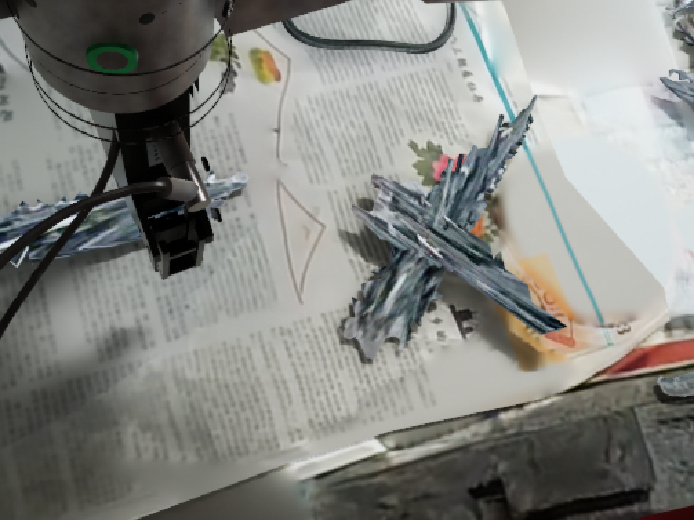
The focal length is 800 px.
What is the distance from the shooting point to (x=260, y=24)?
0.799 ft

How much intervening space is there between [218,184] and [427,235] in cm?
11.7

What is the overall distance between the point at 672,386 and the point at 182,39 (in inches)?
13.88

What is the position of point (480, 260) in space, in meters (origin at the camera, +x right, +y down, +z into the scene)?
(0.072, 0.000, 0.435)

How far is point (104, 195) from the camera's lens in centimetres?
23.2

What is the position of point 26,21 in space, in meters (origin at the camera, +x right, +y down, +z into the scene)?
(-0.084, -0.062, 0.203)

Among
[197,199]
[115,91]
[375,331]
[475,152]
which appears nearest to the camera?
[115,91]

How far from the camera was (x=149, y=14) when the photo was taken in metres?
0.193

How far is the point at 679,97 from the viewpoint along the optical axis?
0.513 meters

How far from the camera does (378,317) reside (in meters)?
0.428

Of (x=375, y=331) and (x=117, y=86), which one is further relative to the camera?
(x=375, y=331)

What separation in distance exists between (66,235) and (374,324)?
19.0 centimetres

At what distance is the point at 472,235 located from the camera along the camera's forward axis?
441 millimetres

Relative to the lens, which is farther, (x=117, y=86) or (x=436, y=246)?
(x=436, y=246)

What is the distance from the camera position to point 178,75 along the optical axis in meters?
0.228

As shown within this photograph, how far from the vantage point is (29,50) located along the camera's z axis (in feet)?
0.729

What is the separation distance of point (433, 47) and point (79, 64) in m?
0.318

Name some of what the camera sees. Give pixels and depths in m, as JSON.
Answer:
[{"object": "black power cord", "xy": [453, 14], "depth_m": 0.495}]
